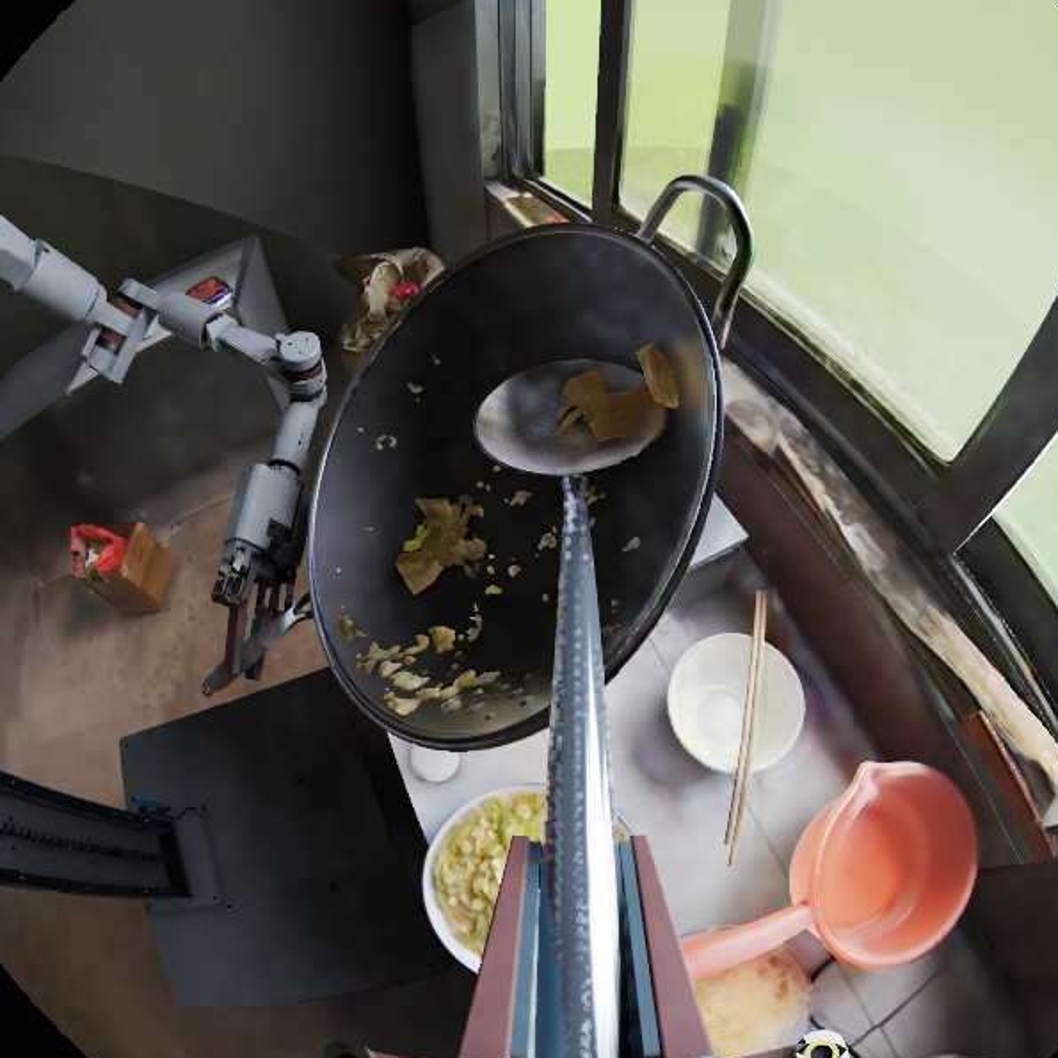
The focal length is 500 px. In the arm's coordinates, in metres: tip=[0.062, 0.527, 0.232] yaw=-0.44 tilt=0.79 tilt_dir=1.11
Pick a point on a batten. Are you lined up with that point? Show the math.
Batten: pixel (980, 680)
Spot straight below the gripper: (564, 845)
Offset right in the picture ≈ 0.352 m
Offset up in the picture ≈ 0.079 m
Picture right, in the arm's axes = (cos(yaw), sin(yaw)) = (cos(-0.44), sin(-0.44)) = (0.905, -0.426)
Picture up, in the arm's axes = (-sin(yaw), cos(yaw)) = (0.426, 0.905)
Move = offset right × picture right + offset up × picture up = 0.352 × (0.905, -0.426) + 0.079 × (0.426, 0.905) = (0.352, -0.078) m
Target = tip + move = (0.062, 0.527) + (0.352, -0.078) = (0.414, 0.449) m
Length of the move = √(0.352² + (-0.078)²) = 0.361 m
Lined up (within 0.02 m)? 0.361 ≥ 0.02, so no
